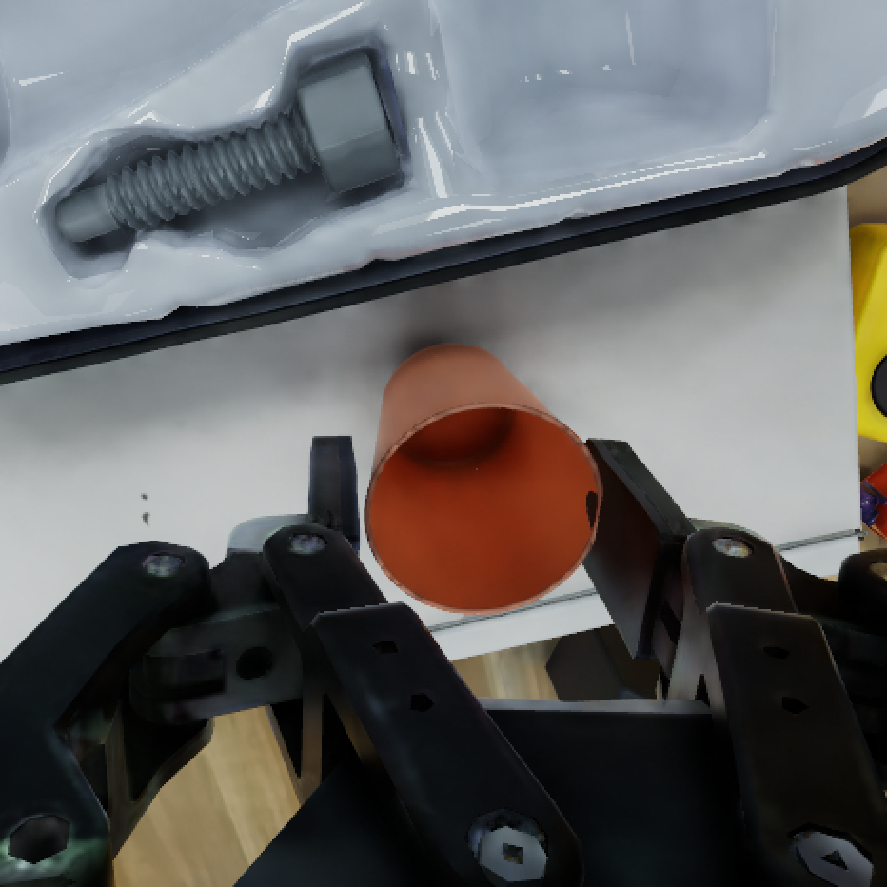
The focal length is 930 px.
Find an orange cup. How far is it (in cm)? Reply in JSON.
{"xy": [539, 516], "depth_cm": 18.2}
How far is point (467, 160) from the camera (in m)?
0.136
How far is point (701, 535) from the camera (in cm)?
12.8
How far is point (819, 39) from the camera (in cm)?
12.3
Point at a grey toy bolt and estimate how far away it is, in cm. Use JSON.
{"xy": [349, 134], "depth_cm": 12.9}
